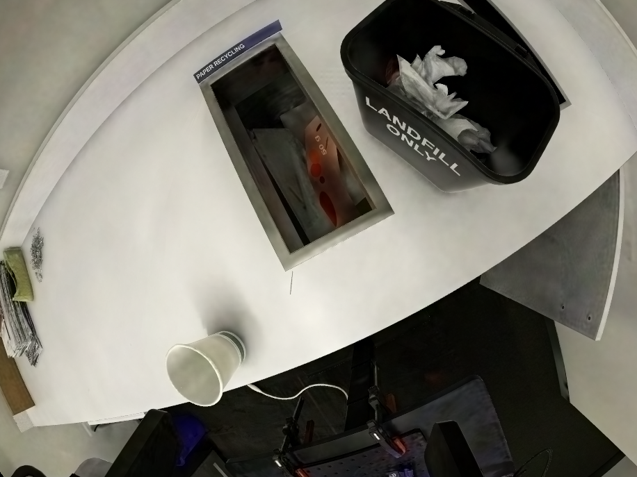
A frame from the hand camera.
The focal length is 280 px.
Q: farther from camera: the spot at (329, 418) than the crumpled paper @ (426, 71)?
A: Yep.
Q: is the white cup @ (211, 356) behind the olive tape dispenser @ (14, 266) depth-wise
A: Nope.
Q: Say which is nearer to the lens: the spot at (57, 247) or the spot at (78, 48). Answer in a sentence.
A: Pretty sure it's the spot at (78, 48).
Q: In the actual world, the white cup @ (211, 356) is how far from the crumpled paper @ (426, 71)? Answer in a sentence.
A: They're about 398 millimeters apart.
